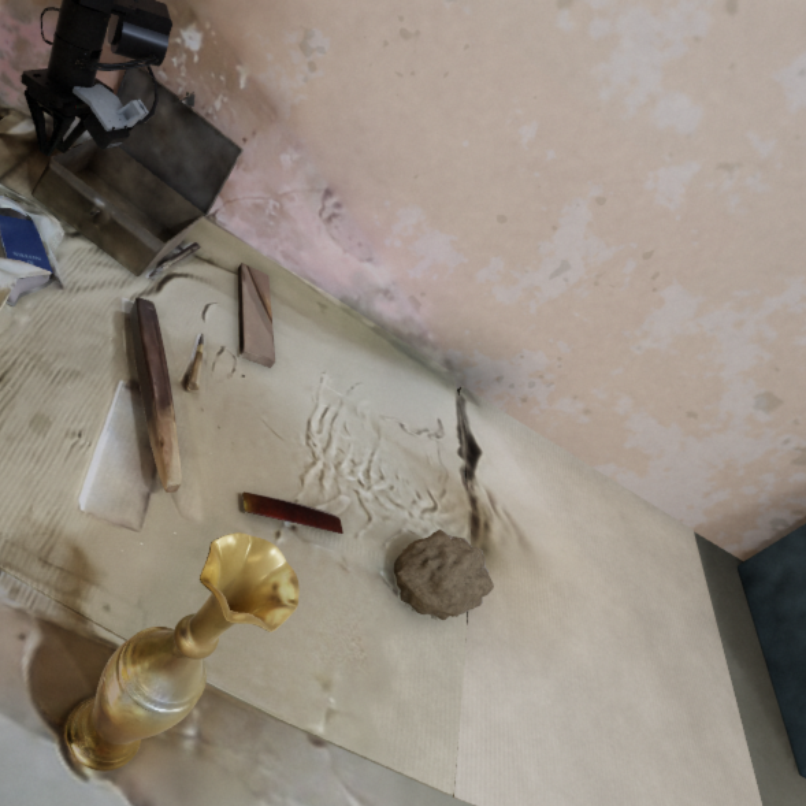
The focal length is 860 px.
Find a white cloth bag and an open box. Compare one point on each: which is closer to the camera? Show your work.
White cloth bag: at (29, 281), depth ≈ 105.9 cm
Open box: at (151, 188), depth ≈ 128.3 cm
Comparison: 105.9 < 128.3
Closer to the camera: white cloth bag
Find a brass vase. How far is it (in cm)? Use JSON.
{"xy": [173, 675], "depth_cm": 67.7}
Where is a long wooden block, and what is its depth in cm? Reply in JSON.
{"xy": [148, 334], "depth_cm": 109.2}
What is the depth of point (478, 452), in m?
1.44
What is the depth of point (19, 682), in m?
0.78
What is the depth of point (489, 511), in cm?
135.9
